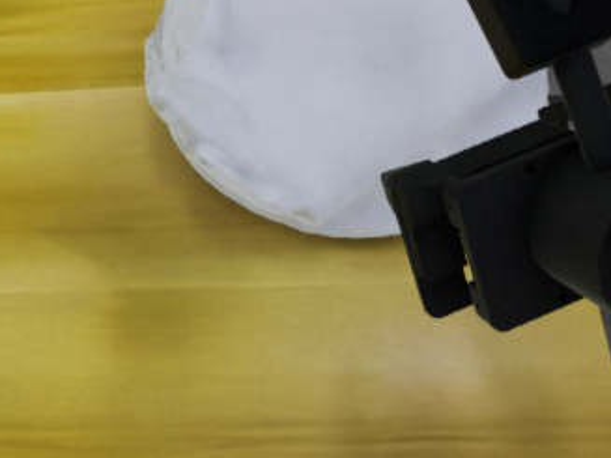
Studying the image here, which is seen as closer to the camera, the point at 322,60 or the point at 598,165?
the point at 598,165

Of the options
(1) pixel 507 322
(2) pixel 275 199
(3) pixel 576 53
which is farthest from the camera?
(2) pixel 275 199

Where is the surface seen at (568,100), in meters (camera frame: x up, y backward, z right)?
(0.047, -0.354, 0.093)

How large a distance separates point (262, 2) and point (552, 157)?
342 millimetres

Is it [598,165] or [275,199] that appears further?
[275,199]

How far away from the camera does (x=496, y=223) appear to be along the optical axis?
377mm

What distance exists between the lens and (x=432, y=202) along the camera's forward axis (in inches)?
15.15

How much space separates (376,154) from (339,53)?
7.5cm

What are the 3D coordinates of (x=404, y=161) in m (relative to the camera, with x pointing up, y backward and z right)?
(0.045, -0.637, 0.064)

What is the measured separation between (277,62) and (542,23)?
0.312m

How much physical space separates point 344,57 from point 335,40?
15mm

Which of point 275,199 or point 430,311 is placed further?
point 275,199

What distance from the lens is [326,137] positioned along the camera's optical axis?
61.9 centimetres

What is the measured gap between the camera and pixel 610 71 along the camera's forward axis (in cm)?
163.0

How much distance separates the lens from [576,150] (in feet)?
1.241

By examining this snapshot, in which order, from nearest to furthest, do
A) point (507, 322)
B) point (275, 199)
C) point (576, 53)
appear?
point (576, 53), point (507, 322), point (275, 199)

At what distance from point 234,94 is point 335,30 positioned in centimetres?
8.8

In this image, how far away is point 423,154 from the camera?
2.114 feet

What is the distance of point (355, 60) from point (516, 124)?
0.127 meters

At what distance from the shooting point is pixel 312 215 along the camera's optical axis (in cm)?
61.8

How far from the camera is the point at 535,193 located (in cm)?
37.7

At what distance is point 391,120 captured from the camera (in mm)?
628

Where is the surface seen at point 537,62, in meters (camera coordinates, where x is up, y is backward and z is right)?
(0.059, -0.341, 0.080)
